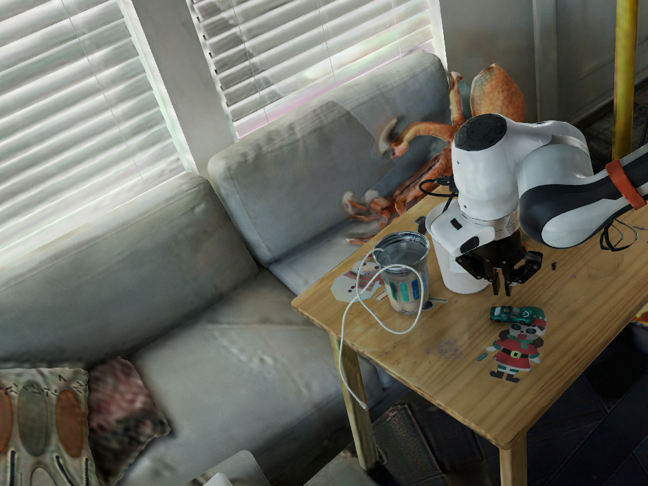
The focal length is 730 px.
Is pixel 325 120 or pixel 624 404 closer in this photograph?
pixel 624 404

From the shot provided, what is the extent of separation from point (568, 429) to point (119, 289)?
1222 mm

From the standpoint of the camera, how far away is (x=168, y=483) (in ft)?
5.75

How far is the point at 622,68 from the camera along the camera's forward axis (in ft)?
8.08

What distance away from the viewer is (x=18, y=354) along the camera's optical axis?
1967 millimetres

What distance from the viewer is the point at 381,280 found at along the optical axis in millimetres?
1376

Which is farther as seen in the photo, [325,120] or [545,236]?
[325,120]

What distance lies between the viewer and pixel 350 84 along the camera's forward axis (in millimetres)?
2312

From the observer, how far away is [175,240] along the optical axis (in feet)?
6.90

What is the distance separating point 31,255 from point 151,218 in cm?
33.2

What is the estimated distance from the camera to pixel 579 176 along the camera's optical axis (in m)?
0.89

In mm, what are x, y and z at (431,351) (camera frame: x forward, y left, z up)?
(1218, -178, -180)

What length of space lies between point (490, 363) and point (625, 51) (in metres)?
1.66

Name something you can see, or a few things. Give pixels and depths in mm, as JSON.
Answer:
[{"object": "white cable", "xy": [400, 333], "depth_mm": 1215}, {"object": "yellow post", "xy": [621, 63], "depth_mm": 2453}, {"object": "green toy car", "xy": [526, 315], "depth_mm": 1216}]

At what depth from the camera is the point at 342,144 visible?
225.4 centimetres

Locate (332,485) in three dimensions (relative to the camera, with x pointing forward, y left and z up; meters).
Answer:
(1.686, -0.020, -0.555)

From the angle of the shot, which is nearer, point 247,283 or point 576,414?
point 576,414

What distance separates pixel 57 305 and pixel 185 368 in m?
0.38
